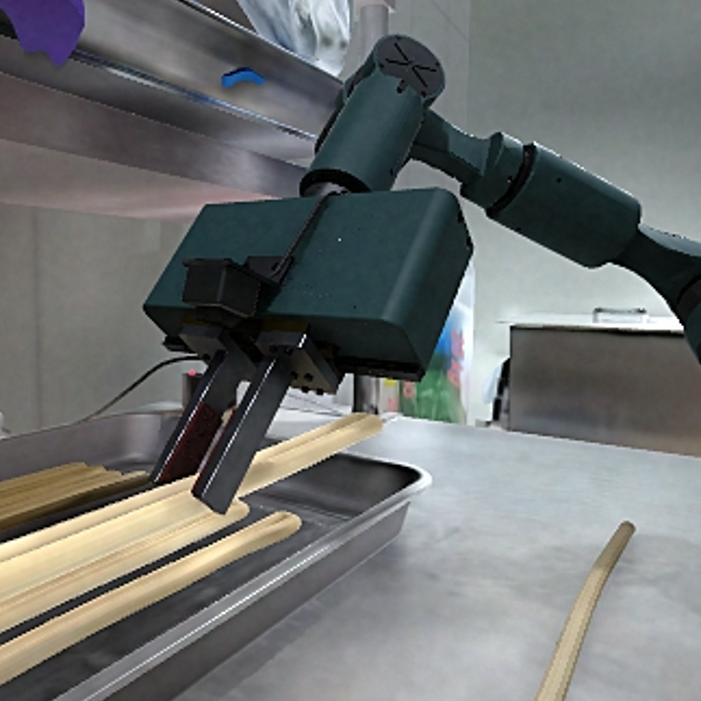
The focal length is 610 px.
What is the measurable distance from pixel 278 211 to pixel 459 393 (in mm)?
1174

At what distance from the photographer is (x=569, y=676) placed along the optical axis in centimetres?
29.2

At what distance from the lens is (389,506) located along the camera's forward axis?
388 mm

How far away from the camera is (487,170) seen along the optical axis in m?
0.419

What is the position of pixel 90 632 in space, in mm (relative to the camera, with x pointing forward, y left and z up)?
(300, 132, -142)

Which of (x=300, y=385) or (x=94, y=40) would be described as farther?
(x=94, y=40)

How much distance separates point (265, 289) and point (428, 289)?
0.074 metres

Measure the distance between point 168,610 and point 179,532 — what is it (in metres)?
0.080

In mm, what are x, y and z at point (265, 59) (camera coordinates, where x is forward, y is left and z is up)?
(424, 62, 210)

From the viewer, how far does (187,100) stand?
1.284 feet

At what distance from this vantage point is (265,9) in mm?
479

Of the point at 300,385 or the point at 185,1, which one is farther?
the point at 185,1

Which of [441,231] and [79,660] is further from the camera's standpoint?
[79,660]

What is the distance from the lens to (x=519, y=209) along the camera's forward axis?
16.81 inches

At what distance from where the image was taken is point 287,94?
459 millimetres

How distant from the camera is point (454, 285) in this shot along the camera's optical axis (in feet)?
0.910

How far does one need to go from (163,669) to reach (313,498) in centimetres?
26.1
